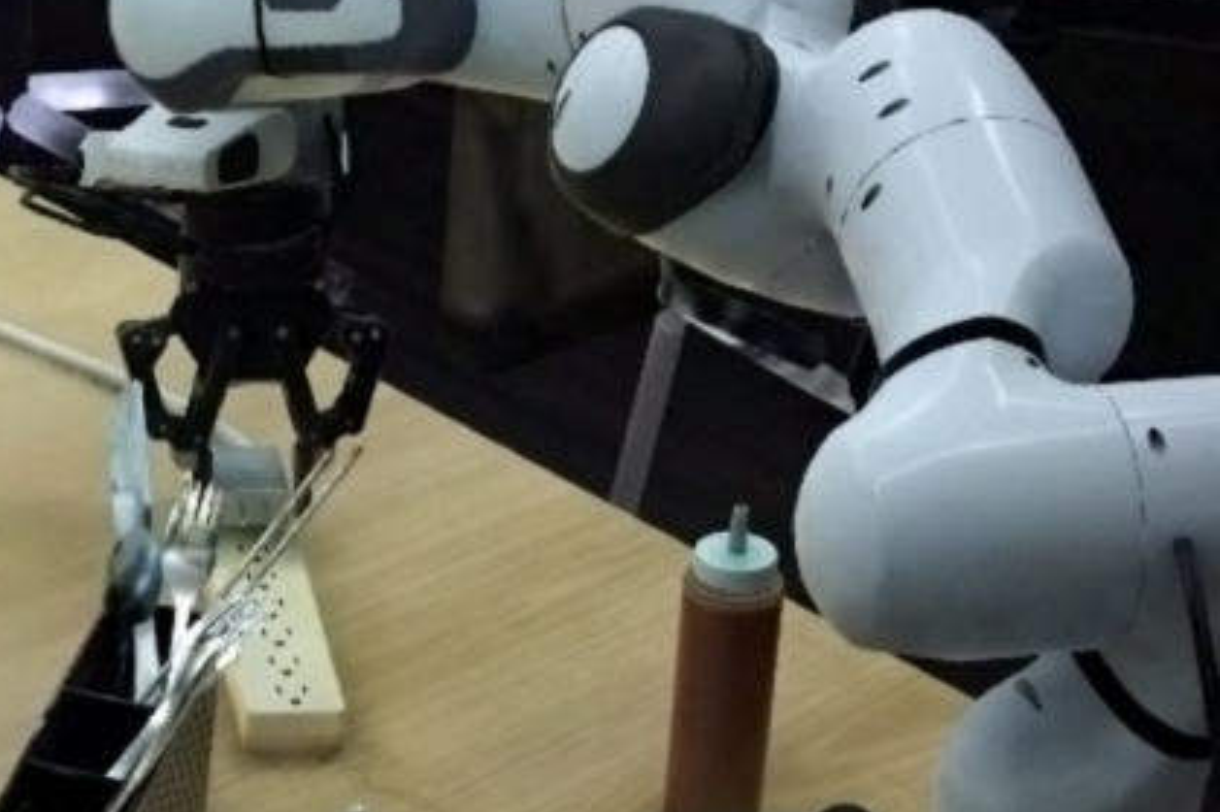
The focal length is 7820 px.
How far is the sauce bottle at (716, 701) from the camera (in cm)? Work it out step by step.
Real size ≈ 4.8 cm
Opposite edges: (672, 697), (771, 706)
Size in pixels = √((771 − 672)² + (706 − 697)²) = 99 px
Distance from the camera = focal length × real size ÷ size in pixels = 7820 × 4.8 ÷ 99 = 379.2 cm
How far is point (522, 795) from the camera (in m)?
3.84
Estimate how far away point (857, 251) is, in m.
3.36
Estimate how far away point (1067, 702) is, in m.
3.29
